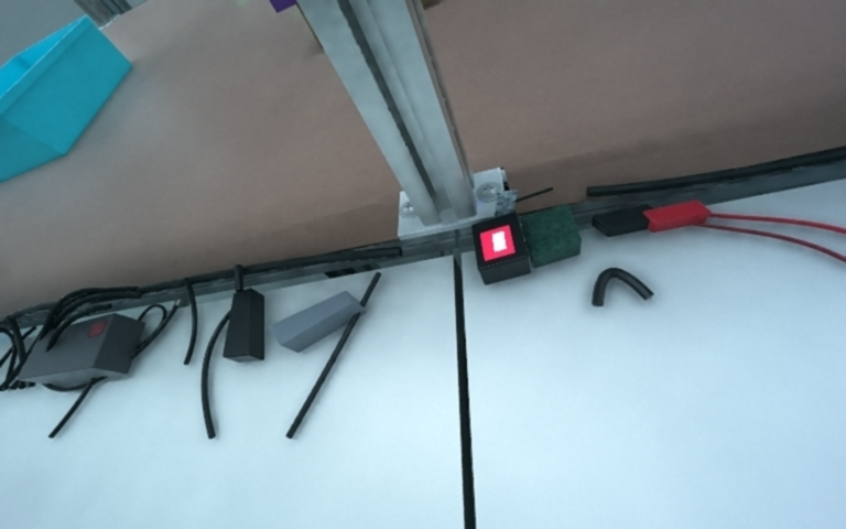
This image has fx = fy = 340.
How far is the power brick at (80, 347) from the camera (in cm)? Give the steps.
Actual span: about 5.1 cm
Opposite edges: (77, 323), (85, 380)
Span in pixels = sqrt((85 - 77)^2 + (380 - 323)^2) = 58 px
Distance from the camera = focal length * actual span / span in pixels = 340 * 5.1 / 58 = 29.9 cm
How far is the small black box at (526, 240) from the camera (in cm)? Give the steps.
Actual span: about 6.2 cm
Opposite edges: (475, 255), (576, 227)
Span in pixels = sqrt((576 - 475)^2 + (255 - 227)^2) = 105 px
Distance from the camera = focal length * actual span / span in pixels = 340 * 6.2 / 105 = 20.1 cm
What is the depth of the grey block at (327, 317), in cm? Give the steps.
Actual span: about 6.2 cm
Opposite edges: (277, 341), (360, 303)
Span in pixels = sqrt((360 - 277)^2 + (341 - 303)^2) = 91 px
Distance from the camera = focal length * actual span / span in pixels = 340 * 6.2 / 91 = 23.2 cm
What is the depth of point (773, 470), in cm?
14.0
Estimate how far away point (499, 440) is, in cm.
17.8
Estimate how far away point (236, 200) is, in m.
0.356
